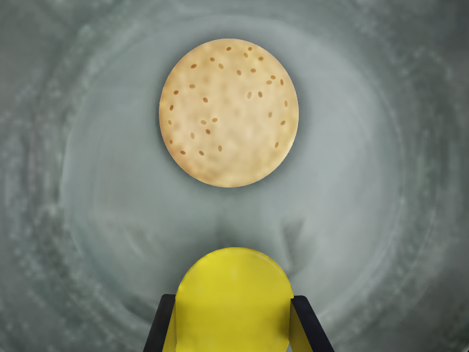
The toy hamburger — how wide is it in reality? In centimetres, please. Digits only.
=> 6.3
